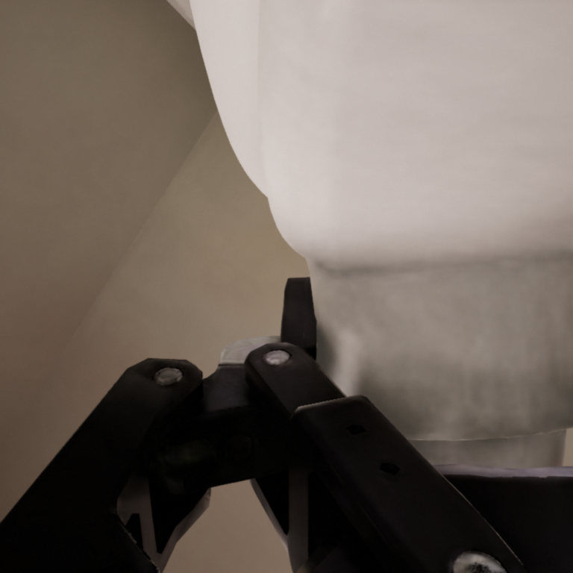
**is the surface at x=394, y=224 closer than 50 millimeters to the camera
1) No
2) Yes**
1

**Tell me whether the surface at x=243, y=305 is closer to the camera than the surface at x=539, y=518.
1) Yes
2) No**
2

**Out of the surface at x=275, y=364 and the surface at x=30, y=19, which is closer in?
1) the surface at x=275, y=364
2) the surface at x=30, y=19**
1

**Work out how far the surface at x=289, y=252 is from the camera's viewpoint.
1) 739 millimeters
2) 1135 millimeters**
2

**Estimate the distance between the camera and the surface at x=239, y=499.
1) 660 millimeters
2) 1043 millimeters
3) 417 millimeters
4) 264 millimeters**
2

